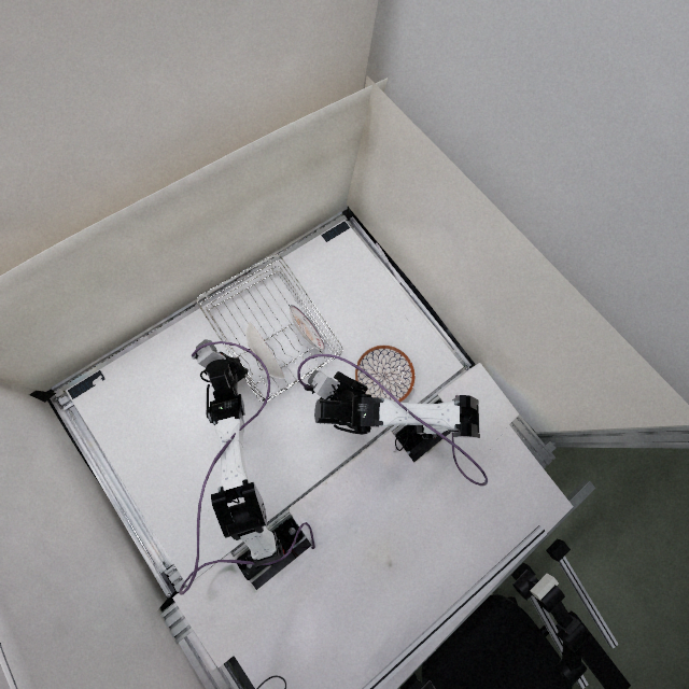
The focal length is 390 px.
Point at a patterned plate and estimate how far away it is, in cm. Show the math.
Position in the image: (306, 328)
Edges: (289, 306), (322, 350)
Span in pixels = sqrt((322 - 289)^2 + (350 - 306)^2) = 55 px
Real span: about 17.7 cm
Distance from the camera = focal length * real span / span in pixels = 390 * 17.7 / 55 = 125.5 cm
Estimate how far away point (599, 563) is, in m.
2.007
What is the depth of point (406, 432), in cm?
129.3
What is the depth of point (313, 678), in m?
1.100
